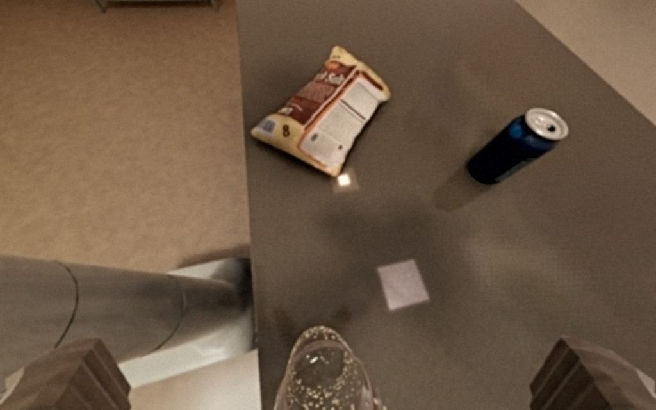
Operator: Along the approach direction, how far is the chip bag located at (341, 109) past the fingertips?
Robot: roughly 34.9 centimetres
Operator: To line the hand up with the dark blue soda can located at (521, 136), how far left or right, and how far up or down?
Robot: 26.7 centimetres right, then 5.1 centimetres up
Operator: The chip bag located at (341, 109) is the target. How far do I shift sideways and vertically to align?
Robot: 2.4 centimetres right, then 8.9 centimetres up
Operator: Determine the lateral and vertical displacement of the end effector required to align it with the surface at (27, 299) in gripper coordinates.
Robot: 28.8 centimetres left, then 8.4 centimetres down
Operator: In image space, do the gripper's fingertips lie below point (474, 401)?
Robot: no
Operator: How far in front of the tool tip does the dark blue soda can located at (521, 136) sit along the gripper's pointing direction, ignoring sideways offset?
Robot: roughly 23.9 centimetres
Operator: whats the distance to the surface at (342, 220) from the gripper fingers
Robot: roughly 24.5 centimetres
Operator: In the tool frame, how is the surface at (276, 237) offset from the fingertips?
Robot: 7.8 centimetres left, then 8.9 centimetres down, then 20.4 centimetres forward
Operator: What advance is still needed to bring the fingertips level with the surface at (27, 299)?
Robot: roughly 8.5 centimetres
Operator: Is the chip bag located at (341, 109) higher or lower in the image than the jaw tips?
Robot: higher
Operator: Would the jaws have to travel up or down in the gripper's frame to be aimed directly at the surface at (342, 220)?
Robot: down
